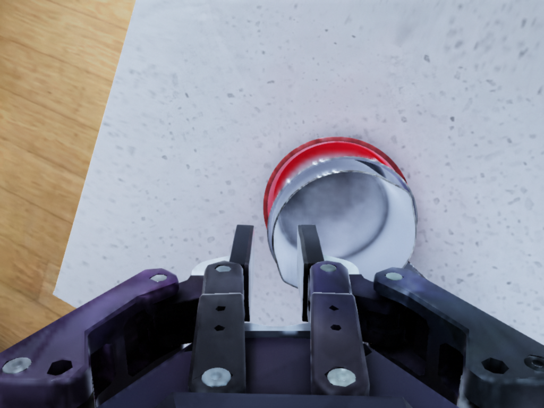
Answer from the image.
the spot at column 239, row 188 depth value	0.282 m
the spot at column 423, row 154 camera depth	0.248 m
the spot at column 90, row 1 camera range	1.366 m
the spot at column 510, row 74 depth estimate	0.231 m
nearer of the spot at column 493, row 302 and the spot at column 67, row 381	the spot at column 67, row 381
